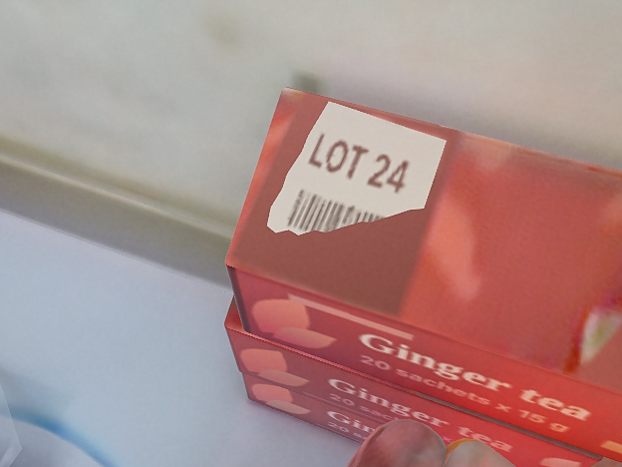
Looking at this photo, is the point at (x=381, y=439) or the point at (x=254, y=209) farther from where the picture was taken? Answer in a sentence.

Out of the point at (x=381, y=439) and the point at (x=254, y=209), the one further from the camera is the point at (x=254, y=209).

Report the depth value at the point at (x=502, y=326). Answer in a sentence.

From the viewpoint of this photo, the point at (x=502, y=326) is 22.0 cm away.

Say the depth of the point at (x=262, y=172). Answer in a sentence.

The z-distance from the camera to the point at (x=262, y=172) is 26.1 cm.

Next: the point at (x=472, y=349) or the point at (x=190, y=258), which is closer to the camera? Answer in a sentence.

The nearer to the camera, of the point at (x=472, y=349) and the point at (x=190, y=258), is the point at (x=472, y=349).

How far away from the viewer does the point at (x=436, y=386) sit? Answer in a sentence.

Seen from the camera, the point at (x=436, y=386) lies at a depth of 25.9 cm.

